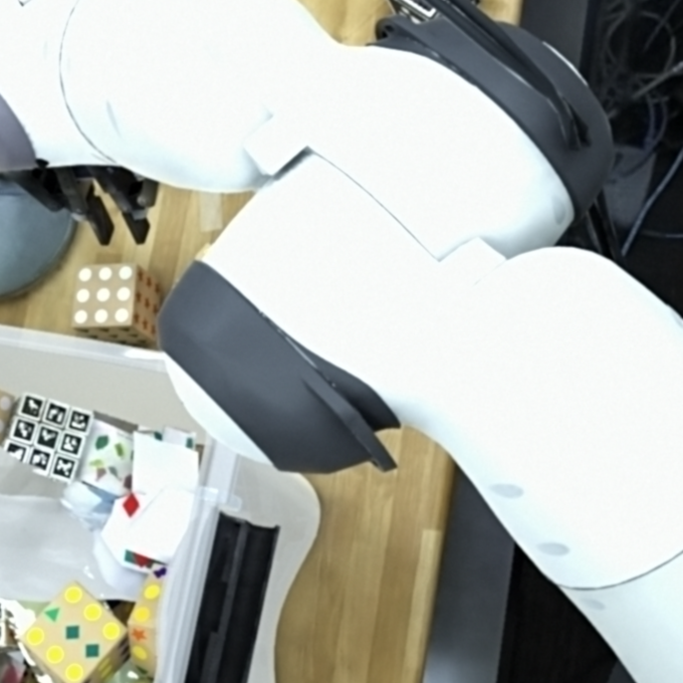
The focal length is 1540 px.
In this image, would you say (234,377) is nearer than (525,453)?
No

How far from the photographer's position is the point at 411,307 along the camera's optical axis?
60.5 centimetres

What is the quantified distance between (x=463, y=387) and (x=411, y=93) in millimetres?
131

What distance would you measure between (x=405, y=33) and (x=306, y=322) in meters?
0.134

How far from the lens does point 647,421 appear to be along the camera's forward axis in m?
0.562

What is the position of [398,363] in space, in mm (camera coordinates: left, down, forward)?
(-22, 9, 602)

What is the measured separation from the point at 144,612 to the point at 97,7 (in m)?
0.534

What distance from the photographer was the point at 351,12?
4.455 ft

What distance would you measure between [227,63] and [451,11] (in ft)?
0.377

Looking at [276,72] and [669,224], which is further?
[669,224]

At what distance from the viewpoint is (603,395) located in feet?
1.832

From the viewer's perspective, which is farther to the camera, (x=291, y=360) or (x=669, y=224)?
(x=669, y=224)

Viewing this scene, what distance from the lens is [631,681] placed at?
1116 millimetres

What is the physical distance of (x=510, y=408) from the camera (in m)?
0.562

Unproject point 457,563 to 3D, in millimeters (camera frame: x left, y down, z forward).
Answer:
(-133, 253, 1793)

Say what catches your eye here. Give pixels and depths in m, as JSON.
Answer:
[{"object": "marker cube", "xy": [53, 439], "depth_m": 1.156}]

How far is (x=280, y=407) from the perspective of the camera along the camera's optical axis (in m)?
0.606

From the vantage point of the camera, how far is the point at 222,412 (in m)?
0.620
